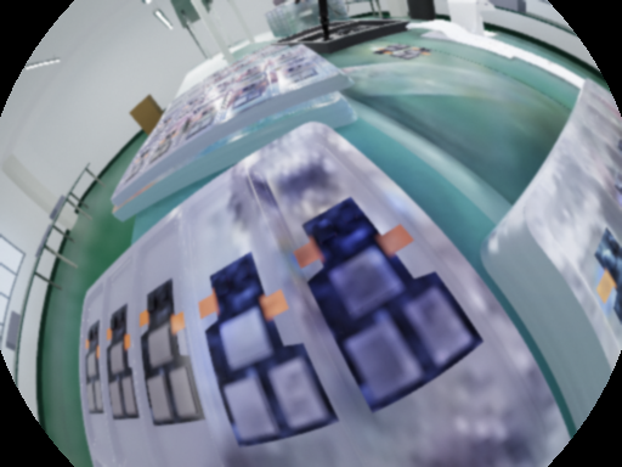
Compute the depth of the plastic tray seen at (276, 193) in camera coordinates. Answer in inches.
It's roughly 5.6 inches from the lens.
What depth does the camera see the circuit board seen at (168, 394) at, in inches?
It's about 3.5 inches away.
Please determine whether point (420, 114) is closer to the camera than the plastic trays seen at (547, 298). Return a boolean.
false
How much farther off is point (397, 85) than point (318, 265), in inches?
Close to 6.4 inches.
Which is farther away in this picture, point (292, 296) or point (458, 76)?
It would be point (458, 76).
